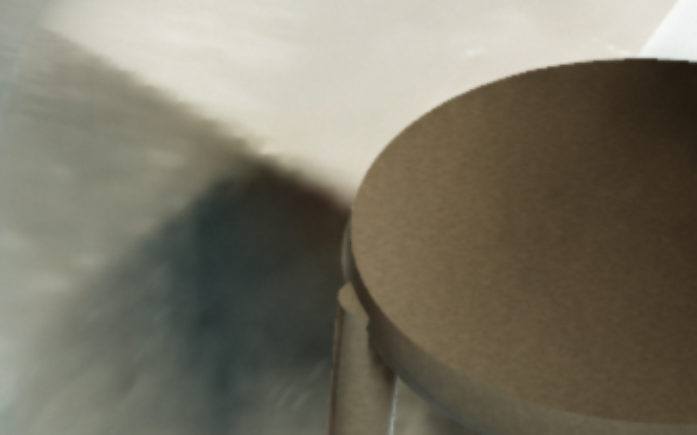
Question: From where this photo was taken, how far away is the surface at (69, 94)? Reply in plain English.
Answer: I'd say 181 cm.

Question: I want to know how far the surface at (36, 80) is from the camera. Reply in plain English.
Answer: Its depth is about 183 cm.

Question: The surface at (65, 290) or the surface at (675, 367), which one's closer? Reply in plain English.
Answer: The surface at (675, 367) is closer.

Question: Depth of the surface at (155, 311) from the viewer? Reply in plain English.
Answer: 151 cm or so.

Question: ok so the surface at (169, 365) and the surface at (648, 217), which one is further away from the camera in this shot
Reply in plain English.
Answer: I'd go with the surface at (169, 365).

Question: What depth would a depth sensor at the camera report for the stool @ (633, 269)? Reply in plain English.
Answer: I'd say 81 cm.

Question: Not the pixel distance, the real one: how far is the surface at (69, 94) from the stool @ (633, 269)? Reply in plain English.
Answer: About 109 cm, straight-line.

